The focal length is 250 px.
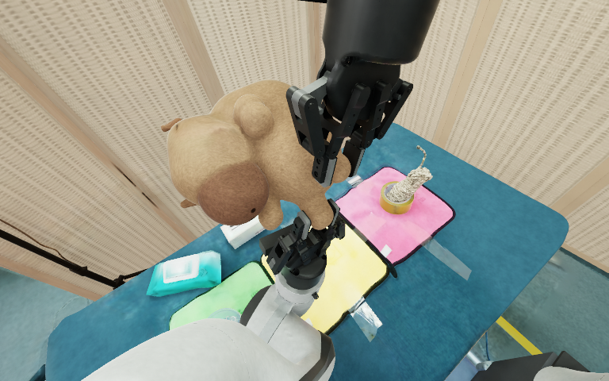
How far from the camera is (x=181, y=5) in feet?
2.43

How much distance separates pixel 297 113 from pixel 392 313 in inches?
24.42

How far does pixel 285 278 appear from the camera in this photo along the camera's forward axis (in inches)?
16.14

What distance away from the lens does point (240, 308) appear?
677 mm

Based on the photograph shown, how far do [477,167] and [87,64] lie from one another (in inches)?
70.96

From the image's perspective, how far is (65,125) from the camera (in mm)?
883

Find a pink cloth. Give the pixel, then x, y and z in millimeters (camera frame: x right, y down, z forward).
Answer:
(428, 207), at (404, 55, 805)

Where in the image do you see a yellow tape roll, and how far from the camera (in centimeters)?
[385, 202], 78.2 centimeters

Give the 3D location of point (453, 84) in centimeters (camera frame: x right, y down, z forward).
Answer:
(73.1, -51.7, 121.0)

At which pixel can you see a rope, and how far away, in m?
(420,175), 0.709 m

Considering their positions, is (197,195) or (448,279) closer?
(197,195)

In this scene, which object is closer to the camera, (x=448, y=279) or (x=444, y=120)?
(x=448, y=279)

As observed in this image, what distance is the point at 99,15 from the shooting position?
707 millimetres

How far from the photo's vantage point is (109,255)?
117.4 cm

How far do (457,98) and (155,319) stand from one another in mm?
1536

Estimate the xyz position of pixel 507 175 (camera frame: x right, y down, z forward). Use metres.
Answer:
(1.087, -0.078, 1.322)

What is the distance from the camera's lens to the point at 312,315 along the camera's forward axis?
2.118ft

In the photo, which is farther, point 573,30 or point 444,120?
point 444,120

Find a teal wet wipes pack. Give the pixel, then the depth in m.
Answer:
(180, 268), 0.732 m

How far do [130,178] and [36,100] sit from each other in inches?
16.72

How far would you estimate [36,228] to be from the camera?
0.91 meters
